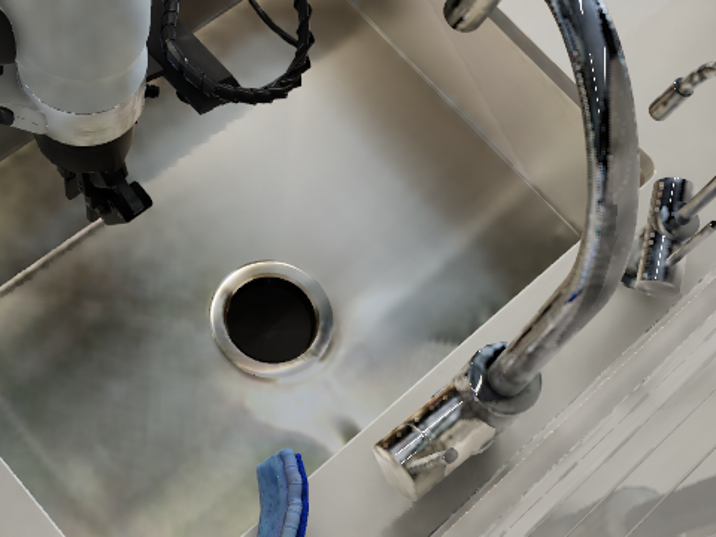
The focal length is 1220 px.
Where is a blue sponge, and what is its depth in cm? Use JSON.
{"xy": [288, 494], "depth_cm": 80.9}
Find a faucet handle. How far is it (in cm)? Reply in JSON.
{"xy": [407, 469], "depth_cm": 80.8}
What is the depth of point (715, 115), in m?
1.058
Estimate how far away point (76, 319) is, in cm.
107.9
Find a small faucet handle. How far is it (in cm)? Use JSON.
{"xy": [666, 269], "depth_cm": 90.4}
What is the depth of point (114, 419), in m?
1.050
